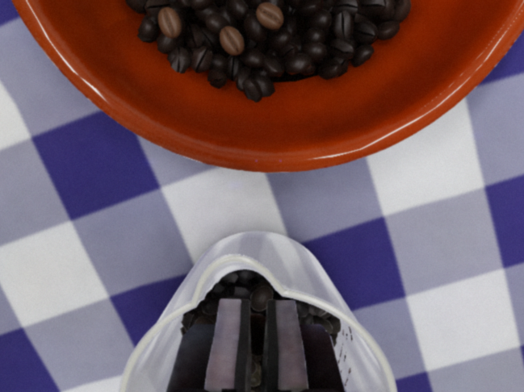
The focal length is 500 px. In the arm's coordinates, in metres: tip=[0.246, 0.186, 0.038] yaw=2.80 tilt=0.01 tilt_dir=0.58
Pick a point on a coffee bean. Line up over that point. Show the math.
Coffee bean: pixel (229, 42)
Where the gripper would land: (259, 272)
Offset right in the image ~ -0.011 m
Offset up in the image ~ 0.068 m
Image right, in the arm's axes = (cos(yaw), sin(yaw)) = (cos(2.80), sin(2.80)) = (-0.942, 0.335)
Image up, in the arm's axes = (-sin(yaw), cos(yaw)) = (-0.335, -0.942)
Move = offset right * image right + offset up * image up = -0.011 * (-0.942, 0.335) + 0.068 * (-0.335, -0.942) = (-0.012, -0.068) m
Goal = tip + move = (0.246, 0.186) + (-0.012, -0.068) = (0.234, 0.118) m
Distance to move = sqrt((-0.012)**2 + (-0.068)**2) = 0.069 m
Lined up already (within 0.02 m)? 0.069 >= 0.02, so no
